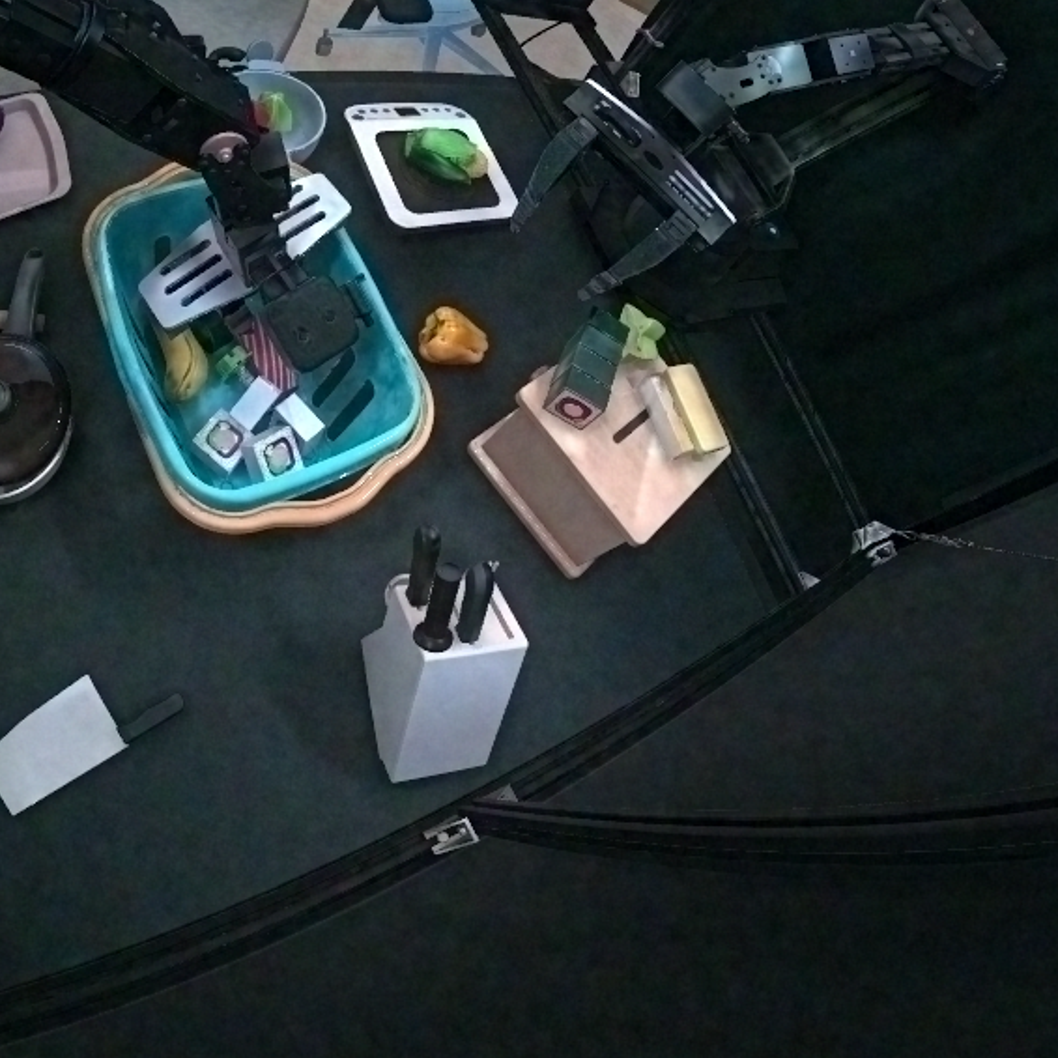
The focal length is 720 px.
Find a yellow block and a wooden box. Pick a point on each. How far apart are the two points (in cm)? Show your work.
Yellow block: at (701, 412), depth: about 58.7 cm
Wooden box: at (563, 486), depth: about 57.3 cm
Offset in the image plane: about 12.7 cm
Depth offset = 58.7 - 57.3 = 1.4 cm
Straight-line distance = sqrt(offset in the image plane^2 + depth offset^2) = sqrt(12.7^2 + 1.4^2) = 12.8 cm
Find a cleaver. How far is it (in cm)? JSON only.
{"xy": [32, 774], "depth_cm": 33.6}
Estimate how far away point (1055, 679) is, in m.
0.269
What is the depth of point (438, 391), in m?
0.632
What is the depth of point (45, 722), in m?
0.356
